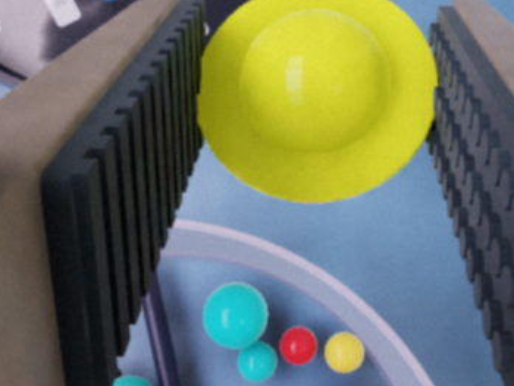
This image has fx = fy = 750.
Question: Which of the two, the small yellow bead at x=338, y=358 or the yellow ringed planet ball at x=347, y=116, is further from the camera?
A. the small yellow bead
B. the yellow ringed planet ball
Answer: A.

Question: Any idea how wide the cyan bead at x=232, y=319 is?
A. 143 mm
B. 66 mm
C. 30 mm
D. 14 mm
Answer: D.

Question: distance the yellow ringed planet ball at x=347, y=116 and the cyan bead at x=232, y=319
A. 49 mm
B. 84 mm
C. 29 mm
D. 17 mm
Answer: B.

